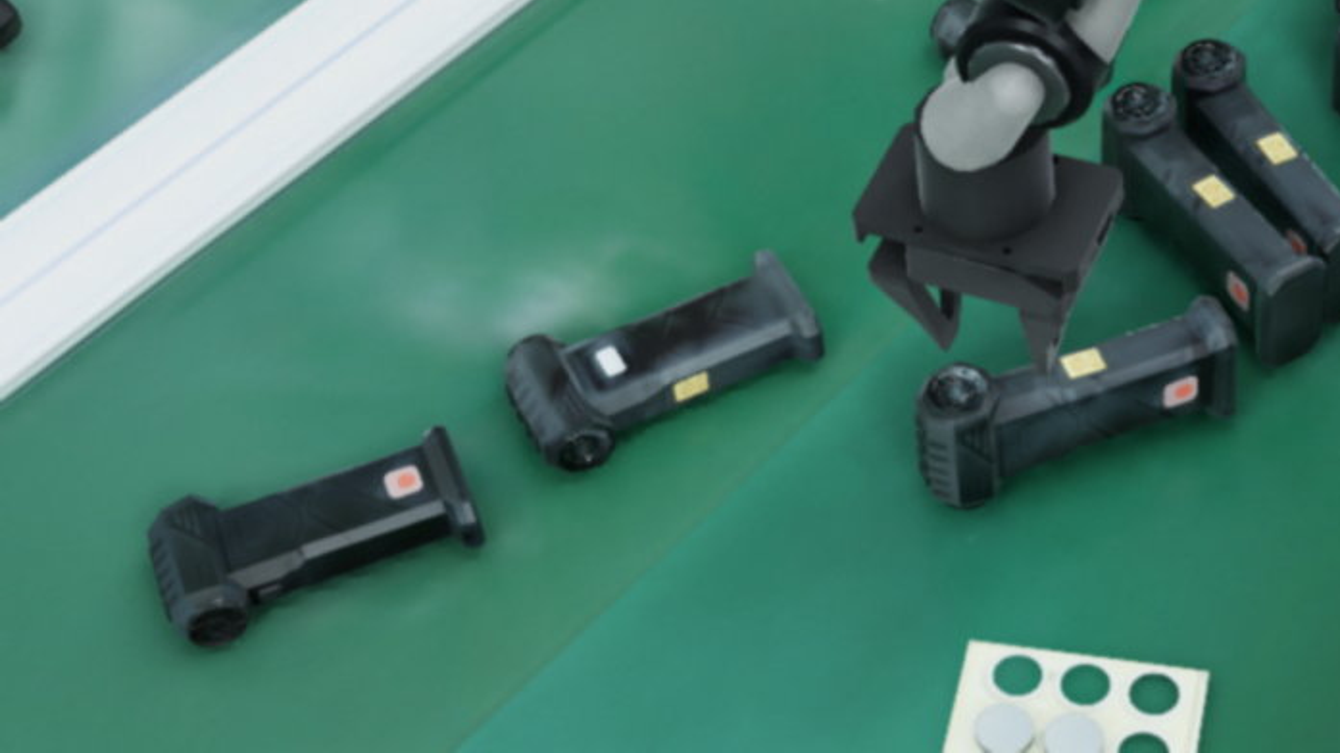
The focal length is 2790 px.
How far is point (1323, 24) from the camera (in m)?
1.541
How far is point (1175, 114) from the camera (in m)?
1.416
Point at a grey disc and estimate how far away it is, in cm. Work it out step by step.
Position in the image: (1008, 730)
Edges: (975, 728), (1033, 728)
Size in pixels = 1033 - 975 = 58 px
Actual size ≈ 2.6 cm
Depth = focal length * actual size / size in pixels = 2790 * 2.6 / 58 = 125.1 cm
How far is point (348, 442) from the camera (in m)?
1.428
